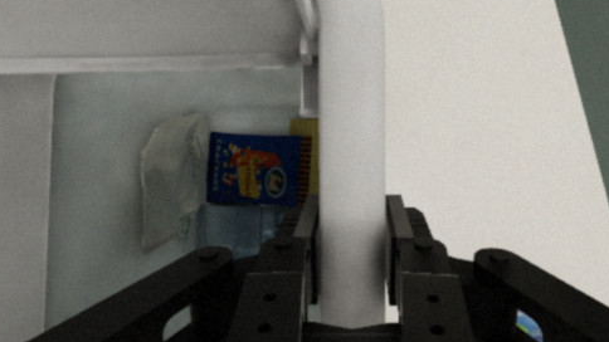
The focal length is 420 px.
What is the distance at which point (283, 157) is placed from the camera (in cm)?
41.5

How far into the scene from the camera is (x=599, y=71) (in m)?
1.289

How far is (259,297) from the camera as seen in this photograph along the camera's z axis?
8.5cm

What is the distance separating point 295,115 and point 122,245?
0.196 meters

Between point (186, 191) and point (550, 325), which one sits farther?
point (186, 191)

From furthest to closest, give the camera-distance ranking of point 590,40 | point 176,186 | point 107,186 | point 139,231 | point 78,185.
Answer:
point 590,40 > point 176,186 > point 139,231 > point 107,186 > point 78,185

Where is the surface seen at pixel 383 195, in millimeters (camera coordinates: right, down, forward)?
(25, 7, 129)

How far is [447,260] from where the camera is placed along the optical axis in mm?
103

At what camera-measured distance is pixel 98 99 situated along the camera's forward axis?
28.9 cm

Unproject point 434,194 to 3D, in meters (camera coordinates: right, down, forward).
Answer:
(0.159, 0.028, 0.500)

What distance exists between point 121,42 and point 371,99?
9.4cm

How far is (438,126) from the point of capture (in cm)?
49.8

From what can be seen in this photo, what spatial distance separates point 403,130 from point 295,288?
1.418 feet

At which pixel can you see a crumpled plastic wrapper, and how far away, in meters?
(185,151), 0.405 meters

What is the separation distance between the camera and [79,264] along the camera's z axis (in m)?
0.278

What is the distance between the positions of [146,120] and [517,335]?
31.1cm

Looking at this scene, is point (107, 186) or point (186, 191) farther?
point (186, 191)

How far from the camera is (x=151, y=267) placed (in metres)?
0.359
